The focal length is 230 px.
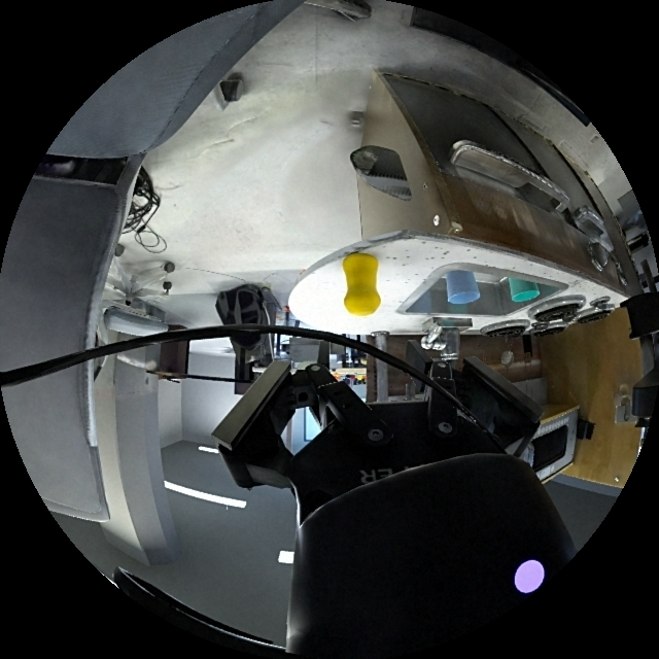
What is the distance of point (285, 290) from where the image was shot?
1736 millimetres

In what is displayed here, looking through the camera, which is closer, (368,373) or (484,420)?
(484,420)

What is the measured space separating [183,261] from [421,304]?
4.552 ft

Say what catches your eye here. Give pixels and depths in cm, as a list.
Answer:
- yellow toy (358, 291): 18.0 cm

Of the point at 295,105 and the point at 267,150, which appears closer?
the point at 295,105

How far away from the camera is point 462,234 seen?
0.168 meters

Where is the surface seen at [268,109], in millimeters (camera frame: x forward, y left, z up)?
(403, 165, 593)

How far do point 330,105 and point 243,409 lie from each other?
0.703m

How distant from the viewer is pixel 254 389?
9.3 centimetres

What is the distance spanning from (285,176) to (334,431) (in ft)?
2.745

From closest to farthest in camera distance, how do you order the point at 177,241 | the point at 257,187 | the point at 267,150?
the point at 267,150, the point at 257,187, the point at 177,241

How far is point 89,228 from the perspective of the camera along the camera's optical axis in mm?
108

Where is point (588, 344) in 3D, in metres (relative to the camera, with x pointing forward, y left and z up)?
(0.338, -0.709, -0.041)

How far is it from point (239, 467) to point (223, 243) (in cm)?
122.4

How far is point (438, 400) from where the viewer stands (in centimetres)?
8.4

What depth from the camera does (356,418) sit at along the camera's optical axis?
0.077 m

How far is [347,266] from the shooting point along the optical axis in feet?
0.630

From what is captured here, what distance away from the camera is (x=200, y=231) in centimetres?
92.7
